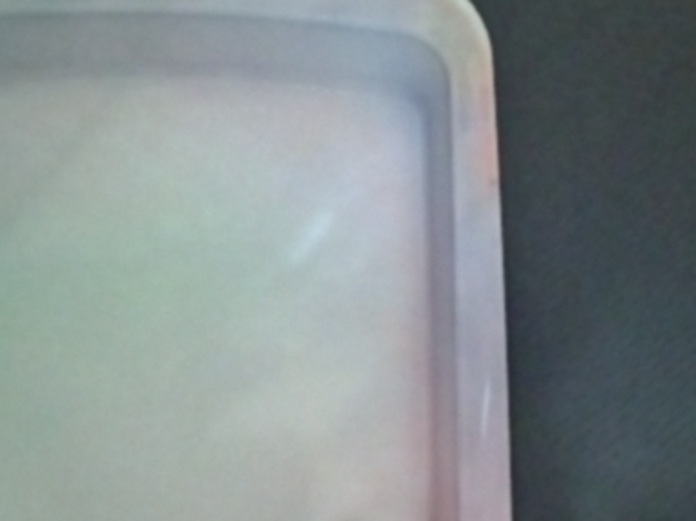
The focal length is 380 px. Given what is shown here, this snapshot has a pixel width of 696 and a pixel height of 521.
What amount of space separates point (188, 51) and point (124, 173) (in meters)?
0.029

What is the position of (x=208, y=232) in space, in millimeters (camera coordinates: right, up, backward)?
(-27, 5, -88)

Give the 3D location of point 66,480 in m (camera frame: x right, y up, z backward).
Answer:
(-0.054, -0.045, -0.087)

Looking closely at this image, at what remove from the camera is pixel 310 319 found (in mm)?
81

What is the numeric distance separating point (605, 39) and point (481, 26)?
0.032 m

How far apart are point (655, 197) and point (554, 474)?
6.2 centimetres

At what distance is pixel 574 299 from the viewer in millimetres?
71

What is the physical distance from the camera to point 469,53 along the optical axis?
2.79 inches

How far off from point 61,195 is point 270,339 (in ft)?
0.177

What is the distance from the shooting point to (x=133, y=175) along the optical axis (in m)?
0.093

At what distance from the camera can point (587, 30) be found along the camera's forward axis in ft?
0.257

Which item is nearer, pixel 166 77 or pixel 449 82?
pixel 449 82

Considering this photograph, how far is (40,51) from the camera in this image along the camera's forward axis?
9.6cm

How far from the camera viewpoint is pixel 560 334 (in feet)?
0.232

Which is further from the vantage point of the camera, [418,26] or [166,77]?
[166,77]

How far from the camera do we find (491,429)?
0.199 feet

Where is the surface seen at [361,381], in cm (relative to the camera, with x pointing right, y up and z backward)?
(0.4, -2.5, -7.7)

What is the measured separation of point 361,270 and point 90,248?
57mm

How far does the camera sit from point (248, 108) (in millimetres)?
90

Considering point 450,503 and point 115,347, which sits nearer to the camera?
point 450,503
